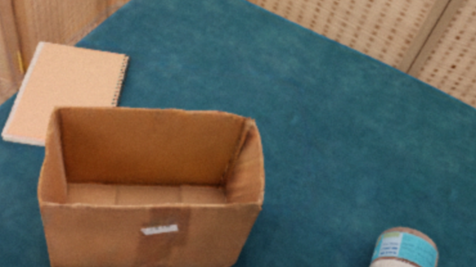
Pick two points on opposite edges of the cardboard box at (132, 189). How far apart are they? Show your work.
True span: about 24.2 cm
Edges: (37, 188), (263, 192)
Apparent span = sqrt((263 - 37)^2 + (192 - 188)^2) = 226 px
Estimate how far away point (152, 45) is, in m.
0.92
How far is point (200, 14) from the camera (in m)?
0.98
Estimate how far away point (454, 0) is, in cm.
119.3
